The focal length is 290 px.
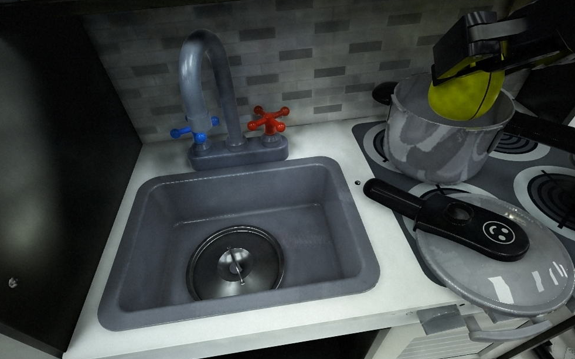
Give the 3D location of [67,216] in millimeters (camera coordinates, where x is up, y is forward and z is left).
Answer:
(-32, 251, 193)

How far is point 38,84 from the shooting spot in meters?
0.236

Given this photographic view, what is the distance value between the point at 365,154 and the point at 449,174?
0.104 metres

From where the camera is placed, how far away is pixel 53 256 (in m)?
0.229

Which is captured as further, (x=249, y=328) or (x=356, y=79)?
(x=356, y=79)

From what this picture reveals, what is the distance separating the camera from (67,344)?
23.2 cm

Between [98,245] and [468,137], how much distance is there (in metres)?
0.384

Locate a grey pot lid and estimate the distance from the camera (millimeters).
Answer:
(463,246), 260 millimeters

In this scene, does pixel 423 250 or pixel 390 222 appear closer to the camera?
pixel 423 250

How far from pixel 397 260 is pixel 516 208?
0.473 ft

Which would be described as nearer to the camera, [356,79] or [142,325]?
[142,325]

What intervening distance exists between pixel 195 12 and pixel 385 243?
0.320 meters

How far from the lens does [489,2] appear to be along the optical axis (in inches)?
13.75

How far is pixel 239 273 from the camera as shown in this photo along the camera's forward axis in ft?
1.080

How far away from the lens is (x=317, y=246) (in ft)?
1.207

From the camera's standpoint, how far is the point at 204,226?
0.399 m

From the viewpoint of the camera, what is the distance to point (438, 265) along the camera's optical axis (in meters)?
0.257

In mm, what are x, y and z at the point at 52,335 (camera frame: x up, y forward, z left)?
(-120, 218, 180)
